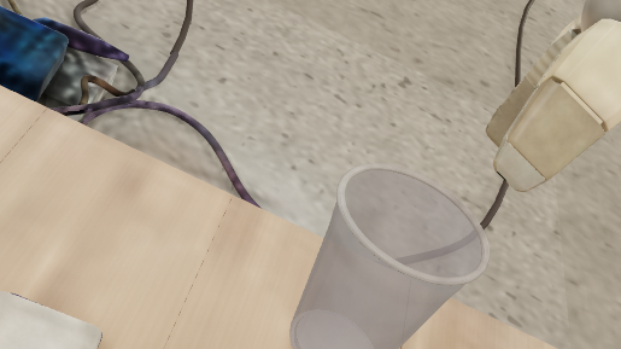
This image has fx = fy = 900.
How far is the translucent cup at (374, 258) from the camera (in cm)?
60.1
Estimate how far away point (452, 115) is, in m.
1.987
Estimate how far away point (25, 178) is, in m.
0.633
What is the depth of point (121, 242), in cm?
62.4
